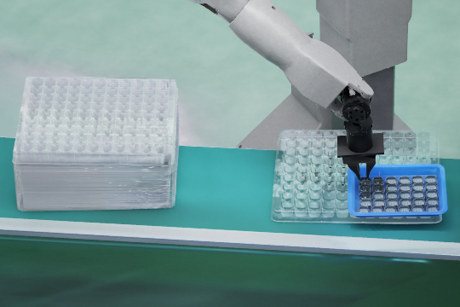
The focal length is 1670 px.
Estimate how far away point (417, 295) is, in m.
3.550
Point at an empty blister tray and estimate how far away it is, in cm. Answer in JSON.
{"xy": [158, 160], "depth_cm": 371.1}
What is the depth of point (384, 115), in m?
4.186
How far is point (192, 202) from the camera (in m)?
3.816
